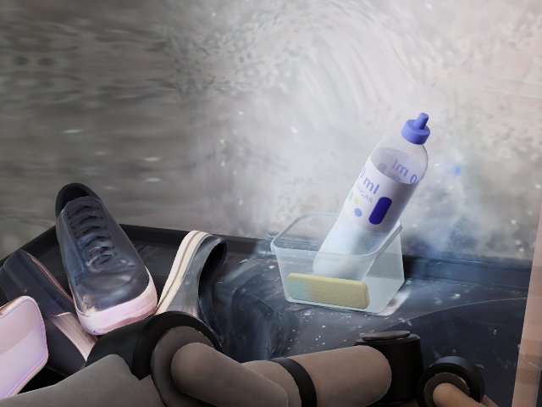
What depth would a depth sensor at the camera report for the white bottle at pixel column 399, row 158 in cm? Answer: 87.2
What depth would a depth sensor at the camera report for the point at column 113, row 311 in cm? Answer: 98.0
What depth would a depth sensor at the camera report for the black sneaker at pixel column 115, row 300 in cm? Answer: 98.2
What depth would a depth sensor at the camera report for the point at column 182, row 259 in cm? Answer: 104.4
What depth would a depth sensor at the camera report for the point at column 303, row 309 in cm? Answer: 98.7
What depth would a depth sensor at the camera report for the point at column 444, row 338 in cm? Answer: 93.2
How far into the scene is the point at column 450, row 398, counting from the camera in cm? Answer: 76.6
